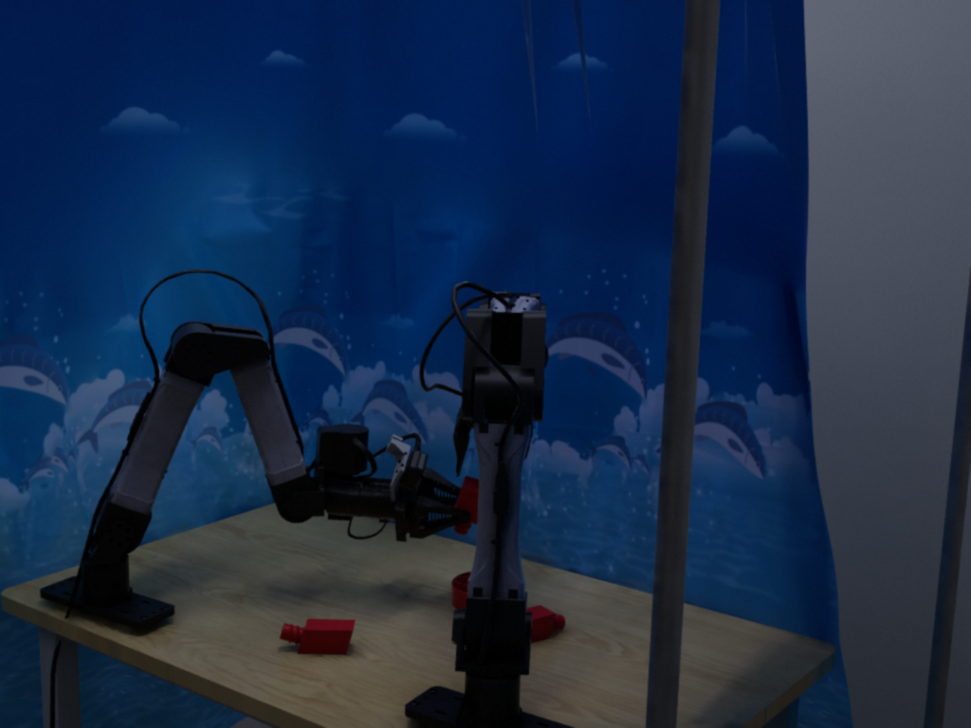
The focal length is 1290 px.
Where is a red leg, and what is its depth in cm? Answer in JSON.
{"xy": [327, 632], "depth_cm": 165.8}
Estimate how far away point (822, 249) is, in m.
2.492
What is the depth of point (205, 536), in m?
2.090
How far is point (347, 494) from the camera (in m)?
1.811
